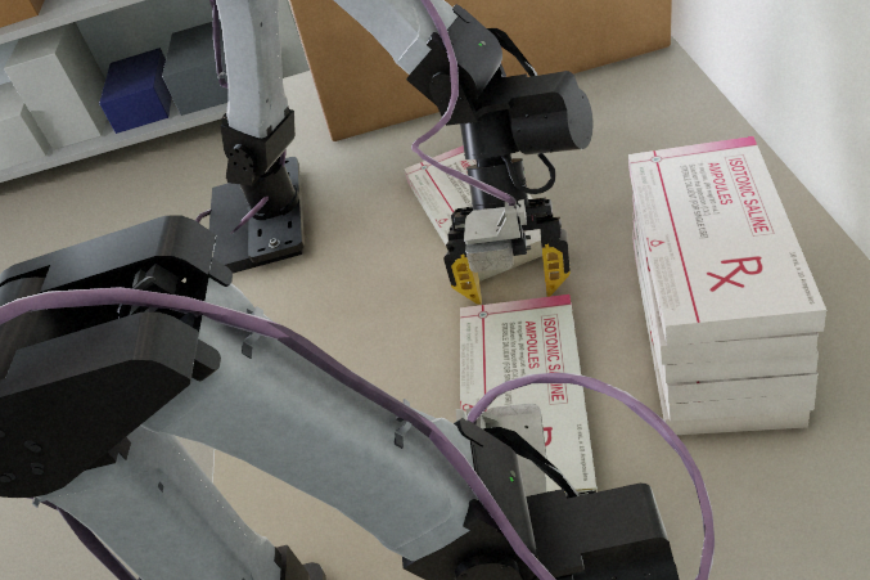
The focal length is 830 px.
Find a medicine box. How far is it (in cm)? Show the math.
Pixel: (725, 226)
Opposite edges: (647, 259), (792, 228)
Size in pixels = sqrt((792 - 647)^2 + (259 - 228)^2) = 148 px
Actual size: about 11.6 cm
Distance from the camera = focal length * actual size / size in pixels = 830 * 11.6 / 148 = 65.1 cm
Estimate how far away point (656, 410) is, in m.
0.74
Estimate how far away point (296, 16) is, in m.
1.08
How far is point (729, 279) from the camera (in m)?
0.65
